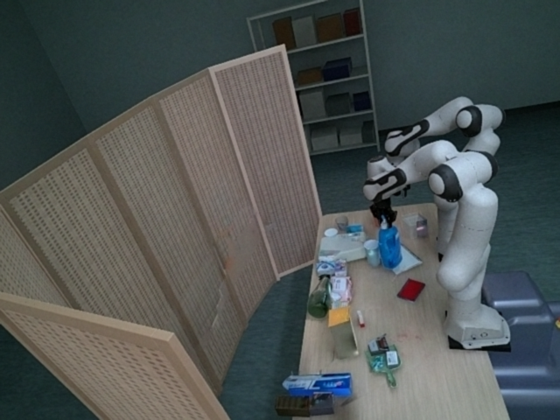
**Question:** Pick the nearer of the blue toothpaste box seen at (303, 382) and the blue pump bottle seen at (388, 261). Tell me briefly.
**Answer:** The blue toothpaste box is nearer the lens.

**Question:** Farther one, the spot at (476, 258) or the green tray seen at (383, 368)? Tell me briefly.
**Answer:** The green tray seen at (383, 368) is farther.

**Question:** At what distance from the camera does the pink wet wipes pack seen at (339, 289) appear? Measure in m. A rough figure will do. Tell me briefly.
**Answer:** I'd say 1.8 metres.

**Question:** If I'm looking through this camera, how far away is the spot at (166, 388)? Measure in m. A rough figure will do. Tell me briefly.
**Answer:** The spot at (166, 388) sits about 0.6 metres away.

**Question:** Depth-wise, which is further back, the white tissue pack seen at (345, 242) or the spot at (64, 324)? Tell me briefly.
**Answer:** I think the white tissue pack seen at (345, 242).

